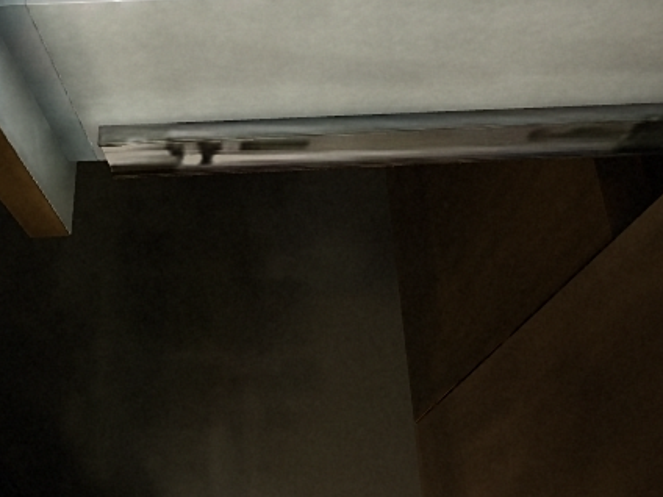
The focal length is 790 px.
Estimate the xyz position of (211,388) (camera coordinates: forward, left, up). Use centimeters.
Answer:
(99.5, 15.1, -17.5)

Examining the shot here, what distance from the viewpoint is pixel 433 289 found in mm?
747

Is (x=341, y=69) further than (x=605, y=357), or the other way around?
(x=605, y=357)

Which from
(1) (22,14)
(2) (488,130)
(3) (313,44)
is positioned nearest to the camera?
(1) (22,14)

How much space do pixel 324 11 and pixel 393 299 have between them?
2.656 feet

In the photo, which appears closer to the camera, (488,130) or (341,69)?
(341,69)

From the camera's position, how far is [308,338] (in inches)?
40.39

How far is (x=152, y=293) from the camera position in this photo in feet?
3.387

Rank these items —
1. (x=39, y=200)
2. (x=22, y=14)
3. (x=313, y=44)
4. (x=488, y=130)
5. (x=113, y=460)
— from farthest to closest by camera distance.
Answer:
1. (x=113, y=460)
2. (x=488, y=130)
3. (x=39, y=200)
4. (x=313, y=44)
5. (x=22, y=14)

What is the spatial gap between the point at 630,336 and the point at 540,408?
0.433 ft

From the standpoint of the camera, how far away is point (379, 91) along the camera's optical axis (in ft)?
1.018

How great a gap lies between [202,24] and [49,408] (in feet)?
2.698

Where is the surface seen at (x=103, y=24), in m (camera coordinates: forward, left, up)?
(0.256, 0.077, 0.076)

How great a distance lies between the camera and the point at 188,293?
40.78 inches

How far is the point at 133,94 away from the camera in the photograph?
0.979 feet

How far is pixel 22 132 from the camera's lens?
0.919 ft

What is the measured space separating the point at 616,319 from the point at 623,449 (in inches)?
2.23

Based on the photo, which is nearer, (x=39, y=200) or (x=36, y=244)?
(x=39, y=200)

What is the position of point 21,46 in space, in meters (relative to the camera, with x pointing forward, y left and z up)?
(0.263, 0.109, 0.071)

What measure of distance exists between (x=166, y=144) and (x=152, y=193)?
78.0 centimetres

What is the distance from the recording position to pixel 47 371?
0.987 m

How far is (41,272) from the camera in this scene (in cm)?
103.1

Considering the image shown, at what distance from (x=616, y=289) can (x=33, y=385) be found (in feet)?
2.659
